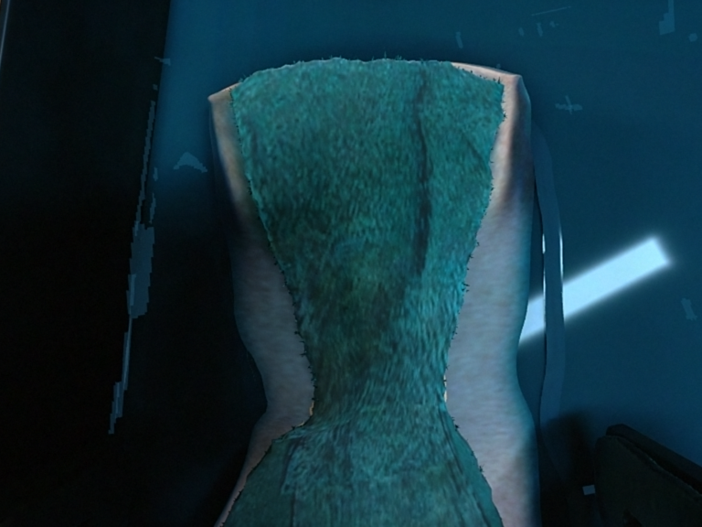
Question: Looking at this photo, what's the depth of the surface at <226, 161>?
(1) 95mm
(2) 50mm
Answer: (1)

Question: distance camera the sponge at <361, 414>
(1) 91mm
(2) 148mm
(3) 396mm
(4) 242mm
Answer: (1)

Question: Guess how far the surface at <426, 300> is from the lens.
(1) 11mm
(2) 45mm
(3) 90mm
(4) 22mm
Answer: (3)

Question: Depth to the surface at <510, 273>, please.
(1) 99mm
(2) 64mm
Answer: (1)

Question: distance the sponge at <361, 414> and the surface at <226, 161>
(1) 49mm
(2) 218mm
(3) 104mm
(4) 23mm
Answer: (1)

Question: Depth estimate for the surface at <664, 207>, please.
(1) 147mm
(2) 103mm
(3) 209mm
(4) 298mm
Answer: (2)

Question: At what distance from the camera does the surface at <163, 372> appear?
(1) 213mm
(2) 105mm
Answer: (2)

